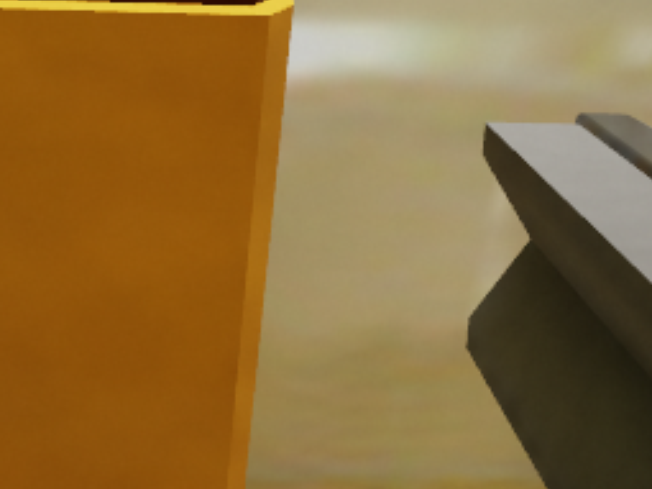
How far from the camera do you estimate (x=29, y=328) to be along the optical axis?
5.83 inches

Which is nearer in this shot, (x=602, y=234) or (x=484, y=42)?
(x=602, y=234)

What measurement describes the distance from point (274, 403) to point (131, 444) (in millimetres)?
76

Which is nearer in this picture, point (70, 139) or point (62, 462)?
point (70, 139)

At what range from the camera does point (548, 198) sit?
9.7 centimetres

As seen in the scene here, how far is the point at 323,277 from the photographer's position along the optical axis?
21.1cm

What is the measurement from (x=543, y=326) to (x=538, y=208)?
0.038 feet

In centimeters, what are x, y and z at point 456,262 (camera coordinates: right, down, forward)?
(1.9, 0.3, 21.1)

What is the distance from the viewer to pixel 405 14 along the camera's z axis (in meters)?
0.172

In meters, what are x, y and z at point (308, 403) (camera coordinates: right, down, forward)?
(-0.003, 0.026, 0.236)

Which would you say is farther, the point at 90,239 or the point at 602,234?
the point at 90,239

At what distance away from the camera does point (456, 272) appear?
21.3 cm

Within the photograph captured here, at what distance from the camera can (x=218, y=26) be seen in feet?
0.417

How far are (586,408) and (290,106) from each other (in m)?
0.094

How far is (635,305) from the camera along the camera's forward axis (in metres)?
0.080

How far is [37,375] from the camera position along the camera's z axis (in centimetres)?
15.2

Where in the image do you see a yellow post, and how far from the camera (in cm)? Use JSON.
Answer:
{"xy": [175, 14], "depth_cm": 12.6}

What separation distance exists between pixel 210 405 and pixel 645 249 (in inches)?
3.25
